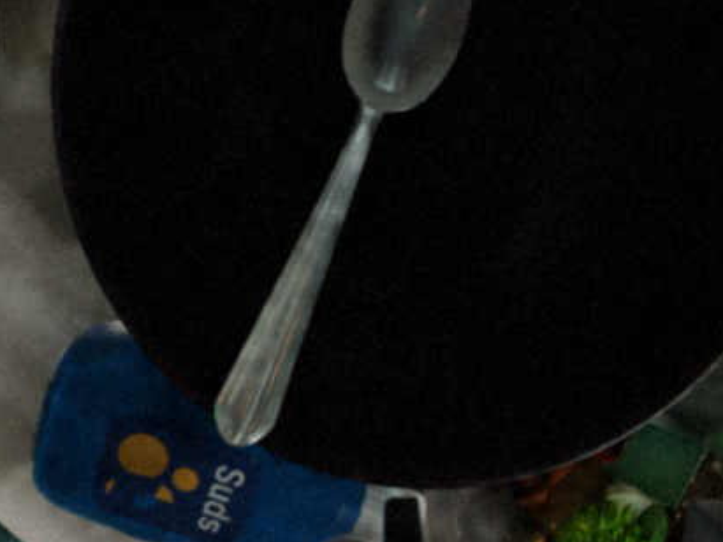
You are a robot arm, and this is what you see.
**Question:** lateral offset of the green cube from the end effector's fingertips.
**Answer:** right: 8.4 centimetres

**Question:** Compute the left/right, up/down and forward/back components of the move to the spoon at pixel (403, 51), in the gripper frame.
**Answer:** left: 2.6 centimetres, then up: 10.0 centimetres, then forward: 9.0 centimetres

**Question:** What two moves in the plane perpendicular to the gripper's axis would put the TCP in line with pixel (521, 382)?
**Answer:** right: 0.8 centimetres, then up: 1.0 centimetres

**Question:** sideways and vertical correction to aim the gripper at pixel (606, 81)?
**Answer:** right: 3.1 centimetres, then up: 9.3 centimetres

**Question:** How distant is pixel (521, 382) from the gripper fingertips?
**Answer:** 8.0 centimetres

